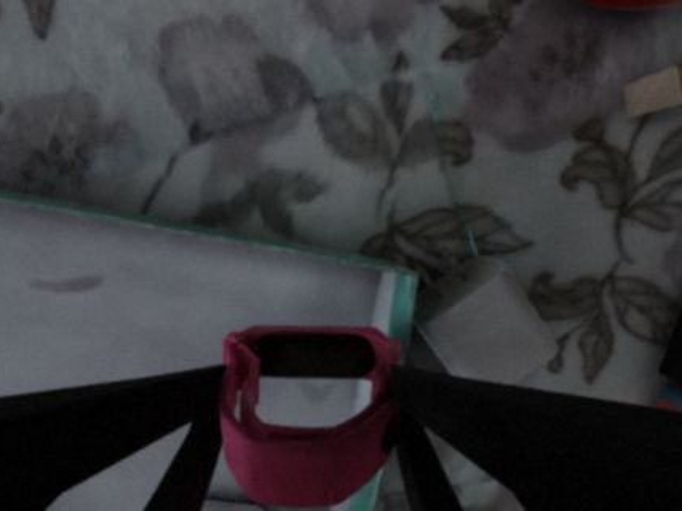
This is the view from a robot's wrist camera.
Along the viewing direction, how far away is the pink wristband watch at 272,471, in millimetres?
60 millimetres
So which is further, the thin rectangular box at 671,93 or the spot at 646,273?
The spot at 646,273
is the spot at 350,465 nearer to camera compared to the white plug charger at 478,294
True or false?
True
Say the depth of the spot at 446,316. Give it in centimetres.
12.1 centimetres
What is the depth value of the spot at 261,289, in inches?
5.5 inches
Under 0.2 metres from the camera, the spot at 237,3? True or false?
True
